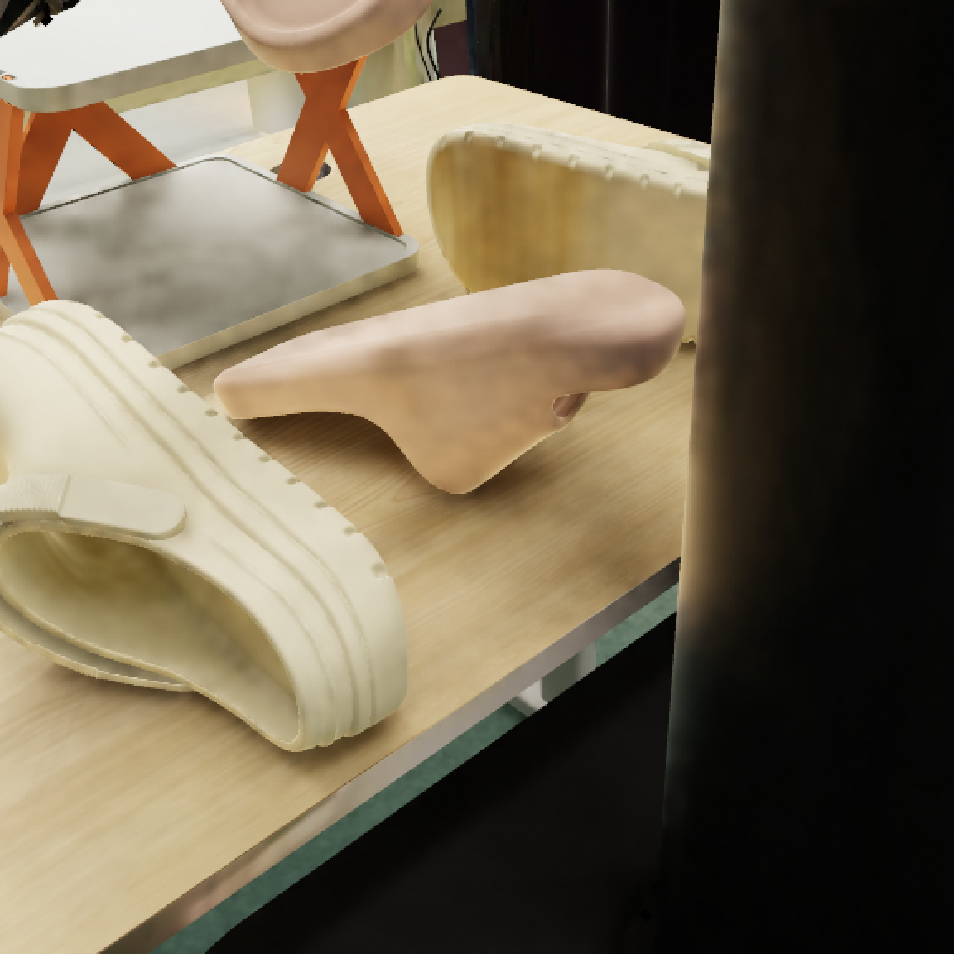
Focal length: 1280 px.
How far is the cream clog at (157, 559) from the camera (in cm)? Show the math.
Real size ~ 11.9 cm
Opposite edges: (67, 667), (254, 445)
Size in pixels = sqrt((254 - 67)**2 + (667 - 445)**2) = 290 px
Distance from the camera = focal length * real size / size in pixels = 1280 * 11.9 / 290 = 52.5 cm
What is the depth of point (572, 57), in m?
2.421
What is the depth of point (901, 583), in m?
0.397
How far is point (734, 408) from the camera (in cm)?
41.5
